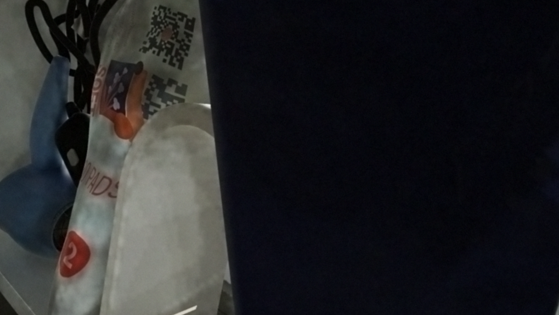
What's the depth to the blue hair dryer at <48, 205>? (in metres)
The camera sees the blue hair dryer at <48, 205> at a depth of 0.375 metres.
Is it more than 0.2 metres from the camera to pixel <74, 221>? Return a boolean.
True
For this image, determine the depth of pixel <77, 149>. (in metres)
Pixel <77, 149> has a depth from the camera of 0.374 metres.
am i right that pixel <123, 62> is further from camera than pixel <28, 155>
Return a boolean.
False
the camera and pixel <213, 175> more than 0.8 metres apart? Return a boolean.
False
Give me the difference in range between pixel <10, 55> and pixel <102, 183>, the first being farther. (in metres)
The difference in camera distance, pixel <10, 55> minus pixel <102, 183>, is 0.170 metres.
